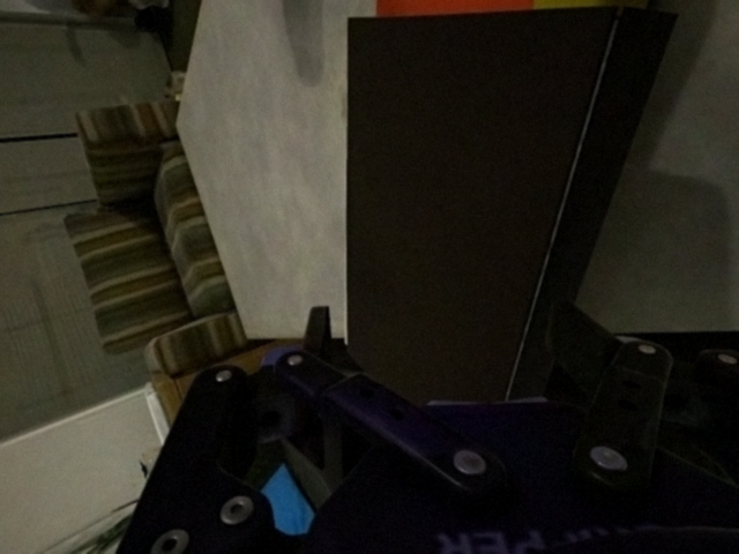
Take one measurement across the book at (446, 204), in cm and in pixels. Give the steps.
Actual span ≈ 15.3 cm
Opposite edges: (345, 203), (609, 206)
Span in the image = √((609 − 345)² + (206 − 203)²) = 264 px
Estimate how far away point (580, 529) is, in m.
0.066
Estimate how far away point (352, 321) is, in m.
0.316
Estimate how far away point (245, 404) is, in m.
0.105
